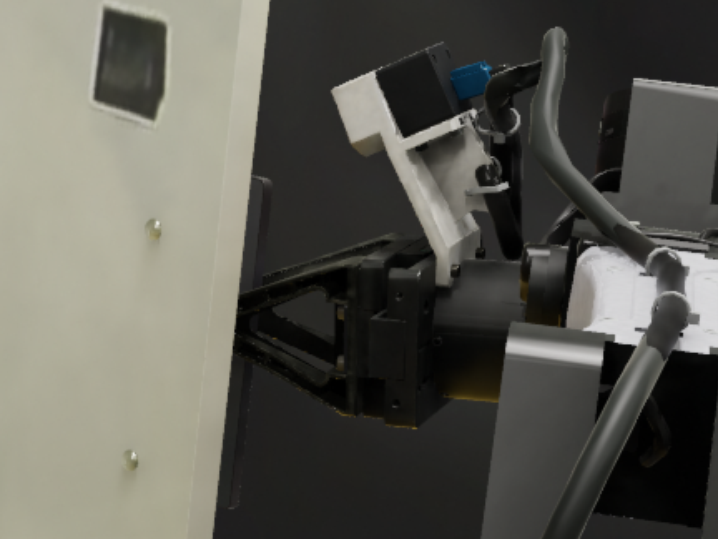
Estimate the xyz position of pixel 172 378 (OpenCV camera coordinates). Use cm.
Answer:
(-7.5, 4.4, 121.3)

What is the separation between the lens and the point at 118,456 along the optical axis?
123.5cm

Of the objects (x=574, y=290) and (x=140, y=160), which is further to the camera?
(x=140, y=160)

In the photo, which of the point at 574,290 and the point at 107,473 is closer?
the point at 574,290

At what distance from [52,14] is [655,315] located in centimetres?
41.2

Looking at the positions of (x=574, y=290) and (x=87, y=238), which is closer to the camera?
(x=574, y=290)

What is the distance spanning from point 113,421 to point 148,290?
58 mm

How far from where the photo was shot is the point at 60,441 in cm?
125.9

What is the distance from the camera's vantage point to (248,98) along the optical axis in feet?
3.903

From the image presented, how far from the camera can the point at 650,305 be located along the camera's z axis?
994 mm

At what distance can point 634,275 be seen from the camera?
1.050 meters

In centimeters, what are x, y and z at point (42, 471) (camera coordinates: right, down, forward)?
(-13.3, 8.5, 126.7)

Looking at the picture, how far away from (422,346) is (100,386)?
0.137m

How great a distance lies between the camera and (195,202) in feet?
3.935

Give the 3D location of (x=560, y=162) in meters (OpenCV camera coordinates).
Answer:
(0.074, -0.039, 1.119)

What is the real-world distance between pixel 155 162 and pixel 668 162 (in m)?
0.204

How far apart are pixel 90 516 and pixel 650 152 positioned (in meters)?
0.275

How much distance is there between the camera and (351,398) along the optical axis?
1213 mm

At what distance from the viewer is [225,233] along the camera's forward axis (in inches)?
47.02

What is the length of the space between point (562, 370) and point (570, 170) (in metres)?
0.219

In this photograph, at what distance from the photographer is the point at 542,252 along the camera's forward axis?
3.731 feet
